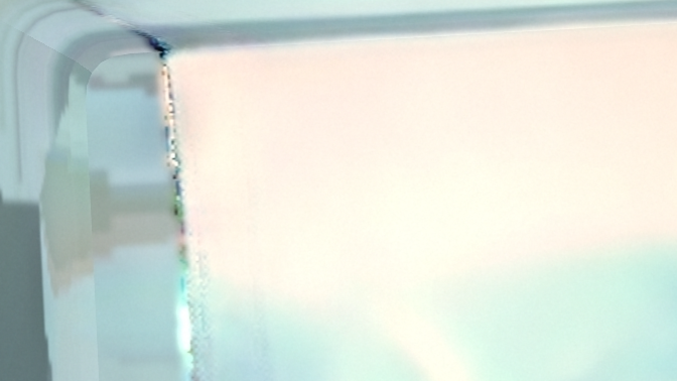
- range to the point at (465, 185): 47.5 cm
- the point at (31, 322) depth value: 40.3 cm
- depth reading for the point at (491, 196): 47.5 cm
